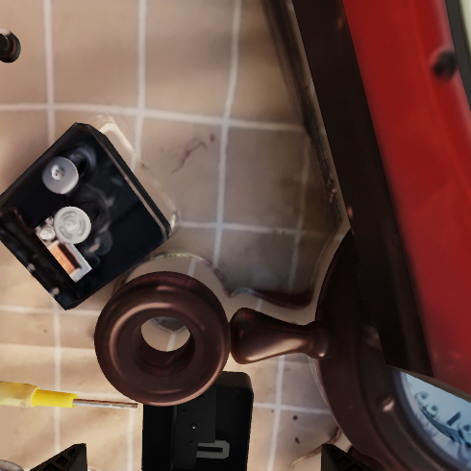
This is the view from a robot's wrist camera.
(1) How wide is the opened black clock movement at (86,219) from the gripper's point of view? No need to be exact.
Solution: 6 cm or so.
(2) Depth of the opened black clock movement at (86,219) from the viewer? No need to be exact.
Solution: About 14 cm.
